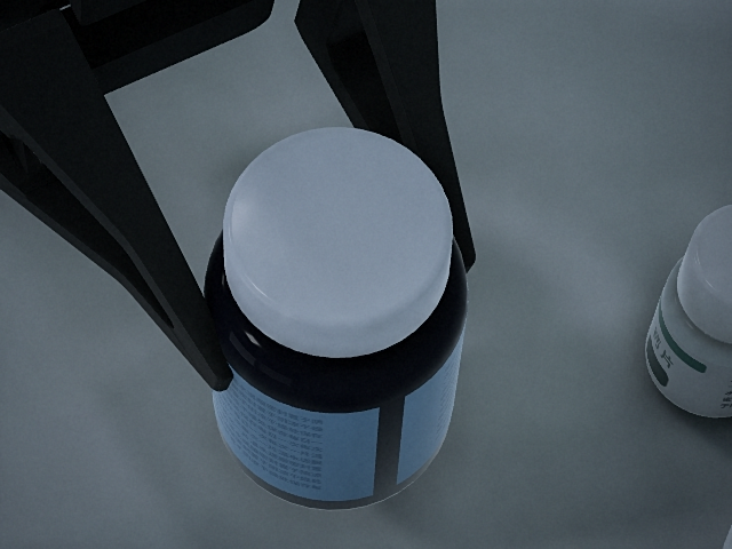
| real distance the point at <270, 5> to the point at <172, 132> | 0.09 metres |
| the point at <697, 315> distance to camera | 0.49 metres |
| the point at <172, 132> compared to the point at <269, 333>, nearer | the point at <269, 333> |
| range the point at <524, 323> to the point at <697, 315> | 0.06 metres |
